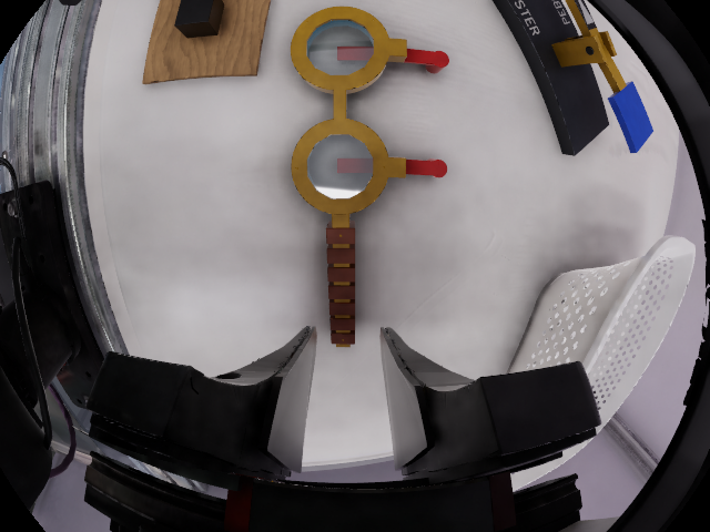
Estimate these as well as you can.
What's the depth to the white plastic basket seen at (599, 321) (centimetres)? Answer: 12.7
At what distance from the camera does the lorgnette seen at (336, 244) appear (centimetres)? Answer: 14.6
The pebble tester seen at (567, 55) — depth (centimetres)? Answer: 11.3
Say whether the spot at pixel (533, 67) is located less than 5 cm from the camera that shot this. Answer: No.
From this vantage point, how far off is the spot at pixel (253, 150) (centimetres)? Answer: 13.2
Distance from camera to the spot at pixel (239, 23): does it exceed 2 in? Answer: Yes.
